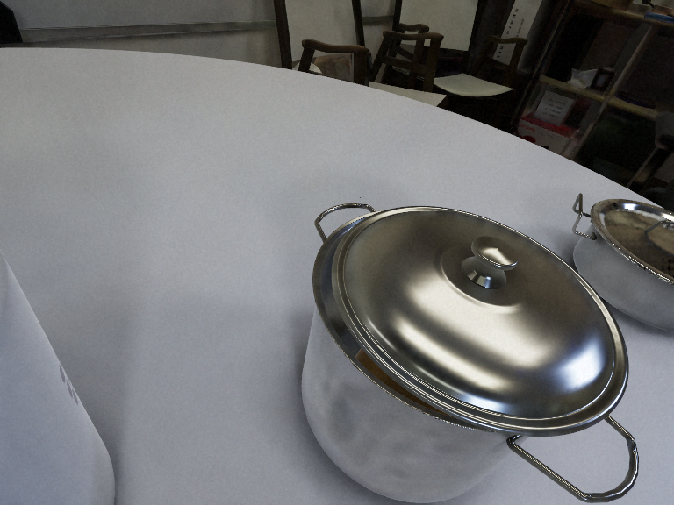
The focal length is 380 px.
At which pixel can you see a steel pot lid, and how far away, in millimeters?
[654,251], 233 millimeters

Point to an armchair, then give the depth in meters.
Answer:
[421, 25], 1.552 meters

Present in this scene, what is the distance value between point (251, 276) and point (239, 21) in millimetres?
1423

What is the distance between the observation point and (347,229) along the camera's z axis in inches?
5.83

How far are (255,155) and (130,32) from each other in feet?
3.581

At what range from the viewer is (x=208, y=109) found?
0.371 meters

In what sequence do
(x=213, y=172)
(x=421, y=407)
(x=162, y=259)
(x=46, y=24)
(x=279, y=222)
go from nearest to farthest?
(x=421, y=407) → (x=162, y=259) → (x=279, y=222) → (x=213, y=172) → (x=46, y=24)

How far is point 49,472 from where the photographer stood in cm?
8.3

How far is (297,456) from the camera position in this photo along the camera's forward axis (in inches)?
5.80

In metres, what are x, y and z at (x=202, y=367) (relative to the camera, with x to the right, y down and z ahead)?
(-0.059, 0.051, 0.168)

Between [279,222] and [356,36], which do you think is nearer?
[279,222]

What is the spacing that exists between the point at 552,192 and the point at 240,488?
1.149 ft

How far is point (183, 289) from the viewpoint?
0.199 metres

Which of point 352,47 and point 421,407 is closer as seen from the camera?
point 421,407

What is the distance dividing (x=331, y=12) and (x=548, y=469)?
5.587ft

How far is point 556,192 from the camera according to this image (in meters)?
0.358

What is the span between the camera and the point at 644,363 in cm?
21.3

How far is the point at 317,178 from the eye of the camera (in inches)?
12.06

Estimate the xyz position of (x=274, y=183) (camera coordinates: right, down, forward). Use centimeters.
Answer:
(-4.7, -5.2, 29.0)
